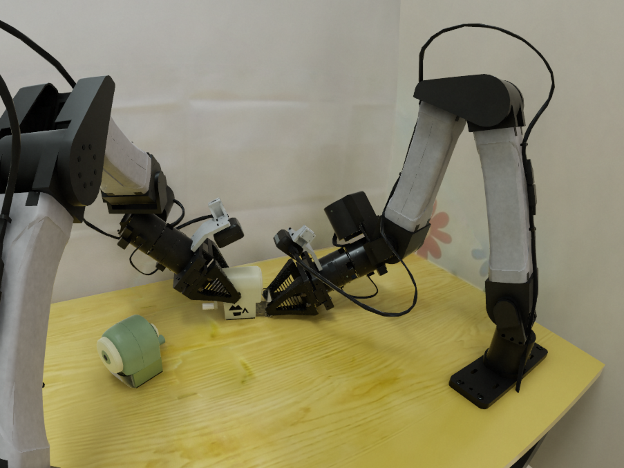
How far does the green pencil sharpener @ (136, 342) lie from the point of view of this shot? 45.9 cm.
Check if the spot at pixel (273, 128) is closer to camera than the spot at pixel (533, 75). No.
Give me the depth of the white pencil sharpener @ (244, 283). 62.0 cm.
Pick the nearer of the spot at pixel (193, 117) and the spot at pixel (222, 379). The spot at pixel (222, 379).
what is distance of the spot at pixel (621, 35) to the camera 46.1 cm.
